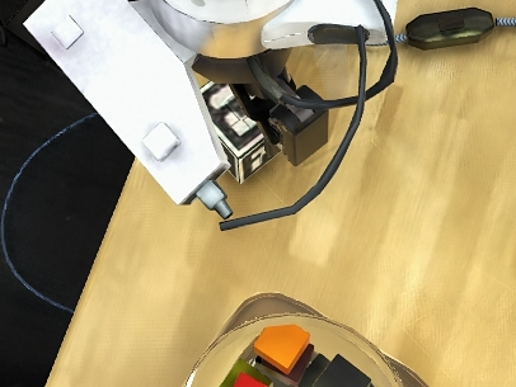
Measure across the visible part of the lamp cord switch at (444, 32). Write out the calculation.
Physical size ≈ 2.5 cm
Opposite edges: (441, 11), (446, 46)
Size in pixels = sqrt((446 - 441)^2 + (46 - 11)^2) = 35 px
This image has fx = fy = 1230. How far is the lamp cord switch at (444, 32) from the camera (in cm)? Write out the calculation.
Distance = focal length * physical size / size in pixels = 1230 * 2.5 / 35 = 87.9 cm
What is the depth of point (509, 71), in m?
0.857
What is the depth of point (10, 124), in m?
1.654
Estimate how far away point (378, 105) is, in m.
0.854
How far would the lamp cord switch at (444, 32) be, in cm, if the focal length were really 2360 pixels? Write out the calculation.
Distance = focal length * physical size / size in pixels = 2360 * 2.5 / 35 = 168.6 cm
